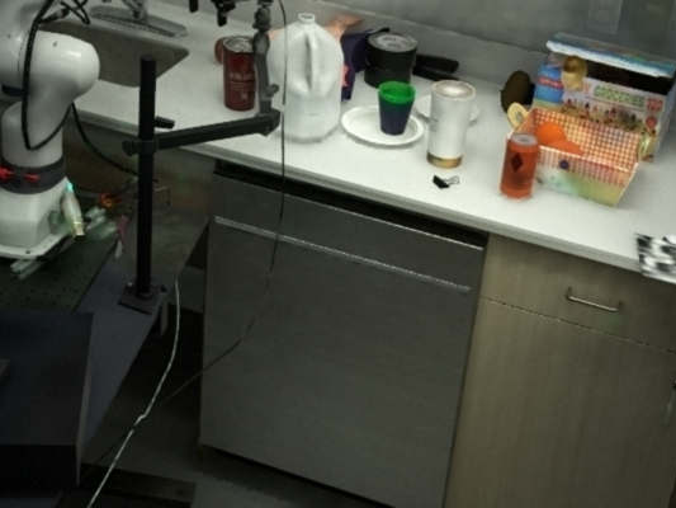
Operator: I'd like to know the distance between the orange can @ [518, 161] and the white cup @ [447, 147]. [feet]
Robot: 0.6 feet
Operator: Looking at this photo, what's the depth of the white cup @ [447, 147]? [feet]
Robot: 9.5 feet
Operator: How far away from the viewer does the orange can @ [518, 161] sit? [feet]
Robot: 9.2 feet
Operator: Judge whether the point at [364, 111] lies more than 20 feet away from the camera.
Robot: no
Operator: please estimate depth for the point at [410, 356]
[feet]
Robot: 9.8 feet
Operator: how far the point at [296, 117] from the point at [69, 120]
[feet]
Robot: 1.7 feet
